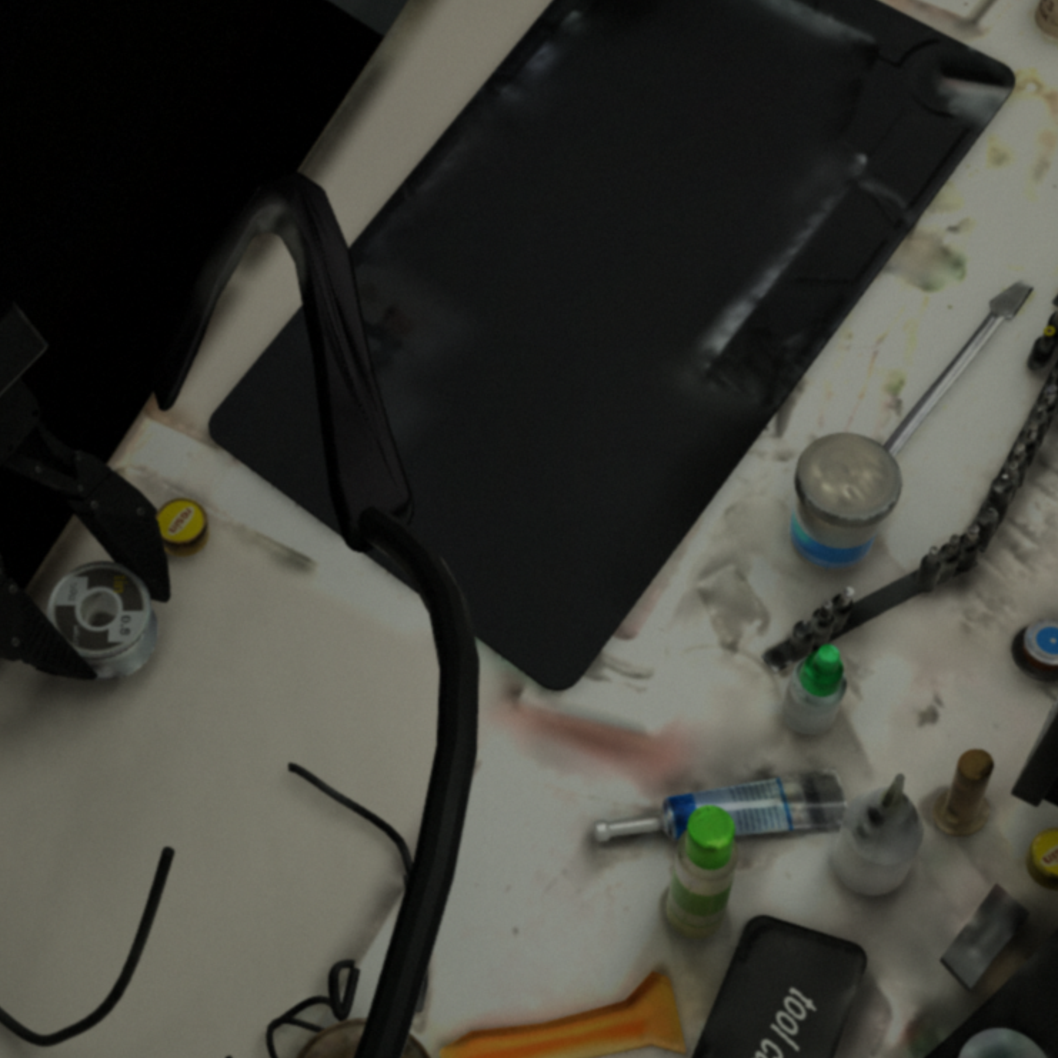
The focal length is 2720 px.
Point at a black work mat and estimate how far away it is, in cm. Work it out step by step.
Pixel: (684, 147)
Edge pixels: (443, 132), (792, 389)
Size in the image = √((792 − 443)² + (389 − 132)²) = 433 px
Real size ≈ 26.5 cm
Distance from the camera = focal length × real size ÷ size in the image = 2720 × 26.5 ÷ 433 = 166.5 cm
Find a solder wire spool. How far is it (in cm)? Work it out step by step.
Pixel: (96, 591)
Edge pixels: (72, 569), (144, 662)
Size in the image = √((144 − 72)² + (662 − 569)²) = 118 px
Real size ≈ 6.3 cm
Distance from the camera = focal length × real size ÷ size in the image = 2720 × 6.3 ÷ 118 = 145.2 cm
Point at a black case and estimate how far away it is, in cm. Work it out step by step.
Pixel: (803, 1001)
Edge pixels: (709, 1012), (833, 1056)
Size in the image = √((833 − 709)² + (1056 − 1012)²) = 132 px
Real size ≈ 6.3 cm
Distance from the camera = focal length × real size ÷ size in the image = 2720 × 6.3 ÷ 132 = 129.8 cm
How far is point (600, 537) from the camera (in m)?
1.50
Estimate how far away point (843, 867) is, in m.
1.38
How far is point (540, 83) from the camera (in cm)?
165.2
